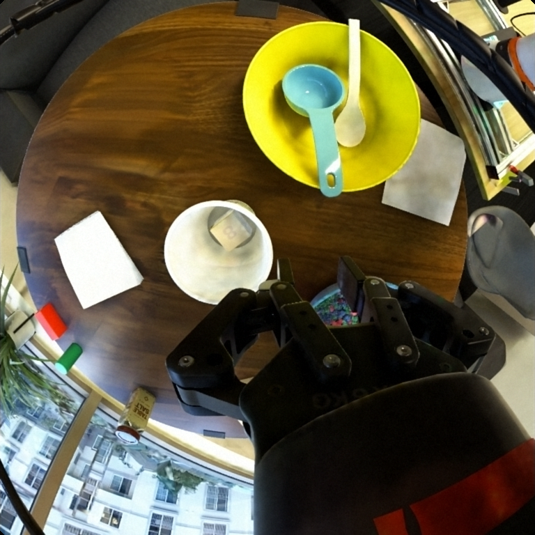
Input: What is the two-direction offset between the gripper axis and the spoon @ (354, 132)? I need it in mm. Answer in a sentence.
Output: Aligning the claw with the spoon @ (354, 132) in the gripper frame takes 72 mm to the right and 108 mm up.
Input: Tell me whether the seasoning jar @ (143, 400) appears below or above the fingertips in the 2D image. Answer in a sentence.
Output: The seasoning jar @ (143, 400) appears below the fingertips in the 2D image.
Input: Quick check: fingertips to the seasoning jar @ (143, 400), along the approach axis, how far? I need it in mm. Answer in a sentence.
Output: The seasoning jar @ (143, 400) lies ahead of the gripper tips, along the gripper axis, by 109 mm.
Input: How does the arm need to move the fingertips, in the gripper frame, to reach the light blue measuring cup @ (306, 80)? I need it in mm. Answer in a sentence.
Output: I can touch the light blue measuring cup @ (306, 80) with my fingertips by moving 14 mm to the right, 164 mm up and 137 mm forward.
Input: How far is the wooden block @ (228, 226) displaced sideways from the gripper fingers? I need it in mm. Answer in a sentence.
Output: The left/right displacement of the wooden block @ (228, 226) relative to the tool tip is 67 mm to the left.
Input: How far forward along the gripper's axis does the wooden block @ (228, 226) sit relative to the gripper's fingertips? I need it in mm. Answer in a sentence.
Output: Depth-wise, along the approach, the wooden block @ (228, 226) lies in front of the fingers by 84 mm.
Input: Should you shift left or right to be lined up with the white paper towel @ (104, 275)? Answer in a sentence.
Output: The lateral correction needed for the white paper towel @ (104, 275) is to the left.
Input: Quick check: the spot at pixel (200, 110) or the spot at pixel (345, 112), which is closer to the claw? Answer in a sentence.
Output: The jaws are nearer to one of the spot at pixel (200, 110) and the spot at pixel (345, 112), namely the spot at pixel (345, 112).
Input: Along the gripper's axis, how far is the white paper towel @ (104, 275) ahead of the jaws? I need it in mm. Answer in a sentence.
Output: The gripper's remaining advance to be level with the white paper towel @ (104, 275) is 136 mm.
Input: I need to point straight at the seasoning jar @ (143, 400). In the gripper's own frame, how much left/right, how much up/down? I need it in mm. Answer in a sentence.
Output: The alignment correction needed for the seasoning jar @ (143, 400) in the gripper's frame is 260 mm to the left and 318 mm down.
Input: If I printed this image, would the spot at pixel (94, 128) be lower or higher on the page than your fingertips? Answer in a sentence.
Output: In the image, the spot at pixel (94, 128) appears higher than the fingertips.
